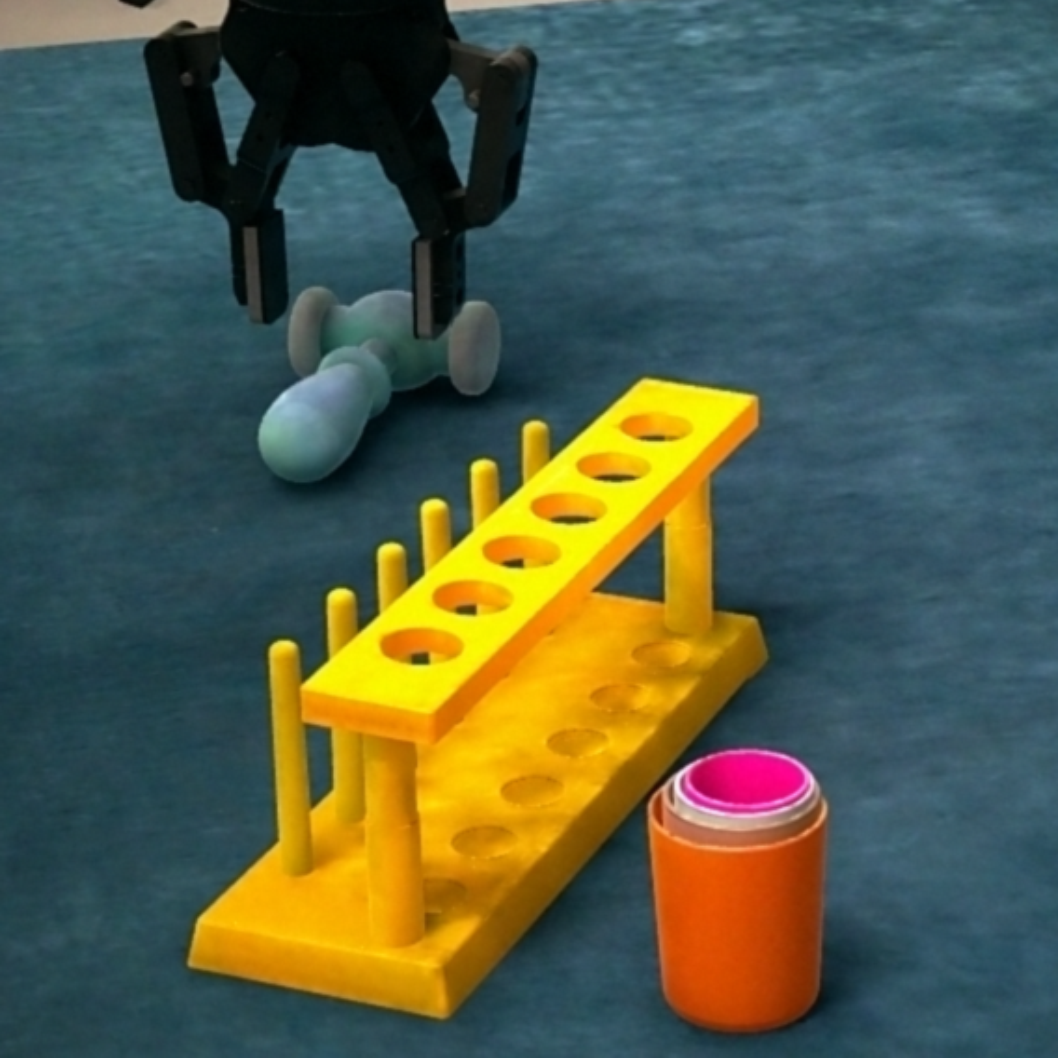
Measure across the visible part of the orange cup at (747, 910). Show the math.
Actual size ≈ 4.3 cm
Edge pixels: (655, 907), (823, 914)
Apparent size = sqrt((823 - 655)^2 + (914 - 907)^2) = 168 px
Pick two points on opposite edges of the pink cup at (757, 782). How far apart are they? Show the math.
Actual size ≈ 3.2 cm
Edge pixels: (685, 782), (810, 782)
Apparent size = 810 - 685 = 125 px
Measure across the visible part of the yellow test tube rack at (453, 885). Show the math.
Actual size ≈ 9.4 cm
Edge pixels: (380, 598), (625, 817)
Apparent size = sqrt((625 - 380)^2 + (817 - 598)^2) = 329 px
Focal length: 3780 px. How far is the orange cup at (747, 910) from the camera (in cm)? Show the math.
Distance = focal length * actual size / apparent size = 3780 * 4.3 / 168 = 96.8 cm
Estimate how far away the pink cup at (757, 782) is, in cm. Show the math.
Distance = focal length * actual size / apparent size = 3780 * 3.2 / 125 = 96.8 cm
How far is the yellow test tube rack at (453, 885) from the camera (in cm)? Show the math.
Distance = focal length * actual size / apparent size = 3780 * 9.4 / 329 = 108.0 cm
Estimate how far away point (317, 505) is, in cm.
128.8
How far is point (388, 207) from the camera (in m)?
1.586
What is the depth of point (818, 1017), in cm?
97.2
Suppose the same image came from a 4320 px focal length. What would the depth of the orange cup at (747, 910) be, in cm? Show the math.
Distance = focal length * actual size / apparent size = 4320 * 4.3 / 168 = 110.6 cm
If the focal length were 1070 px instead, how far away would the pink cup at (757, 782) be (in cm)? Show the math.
Distance = focal length * actual size / apparent size = 1070 * 3.2 / 125 = 27.4 cm
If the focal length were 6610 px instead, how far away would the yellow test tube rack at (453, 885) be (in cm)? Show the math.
Distance = focal length * actual size / apparent size = 6610 * 9.4 / 329 = 188.9 cm
